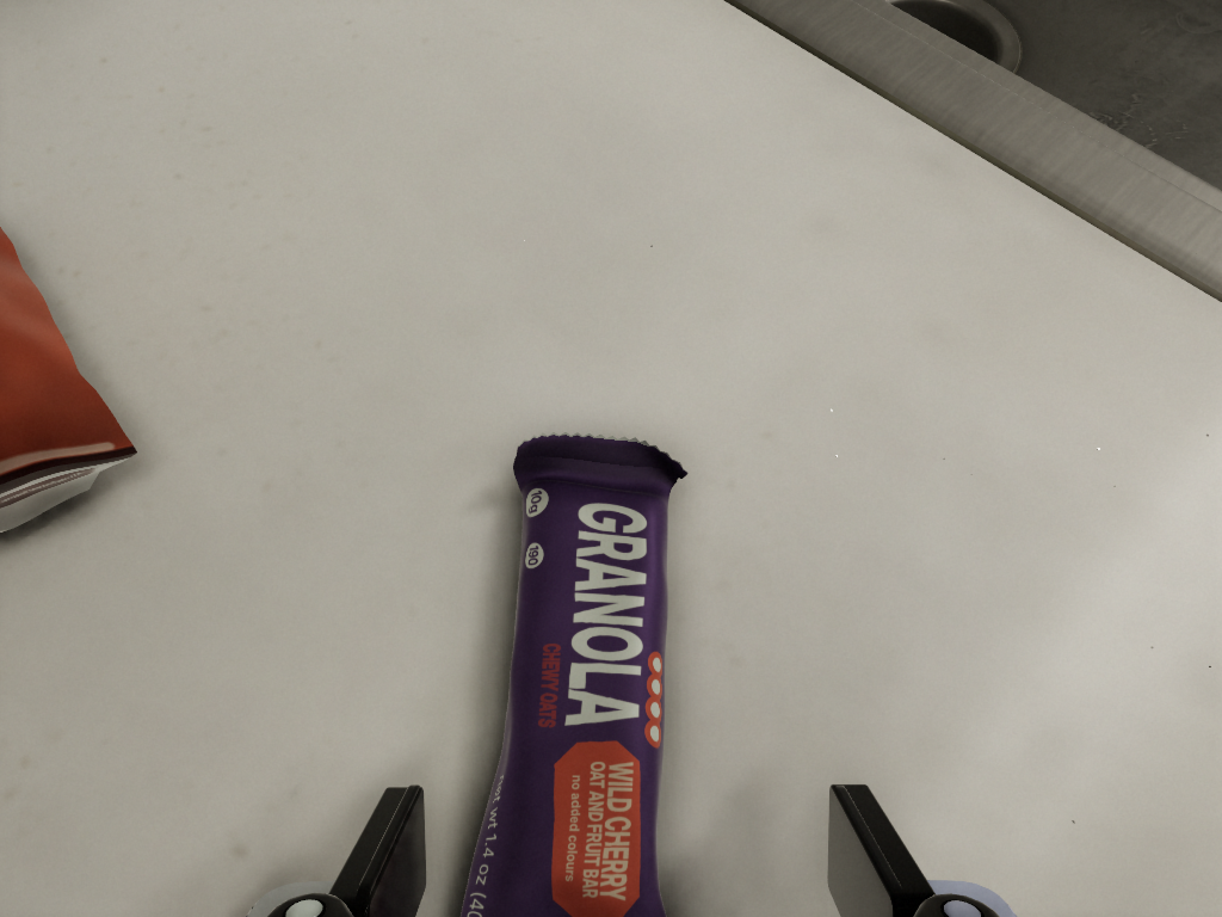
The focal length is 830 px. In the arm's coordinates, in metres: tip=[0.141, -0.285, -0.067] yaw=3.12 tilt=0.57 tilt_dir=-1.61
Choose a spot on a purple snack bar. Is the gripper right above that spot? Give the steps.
Purple snack bar: at (562, 830)
Where the gripper would land: (625, 809)
Offset right in the image ≈ -0.014 m
Offset up in the image ≈ -0.003 m
Image right, in the arm's axes = (cos(yaw), sin(yaw)) = (cos(3.12), sin(3.12)) = (-1.000, 0.022)
Image up, in the arm's axes = (-sin(yaw), cos(yaw)) = (-0.022, -1.000)
Move = offset right × image right + offset up × image up = -0.014 × (-1.000, 0.022) + (-0.003) × (-0.022, -1.000) = (0.014, 0.003) m
Goal = tip + move = (0.141, -0.285) + (0.014, 0.003) = (0.155, -0.282) m
Length of the move = √(0.014² + 0.003²) = 0.014 m
Lined up (within 0.02 m)? 0.014 < 0.02, so yes
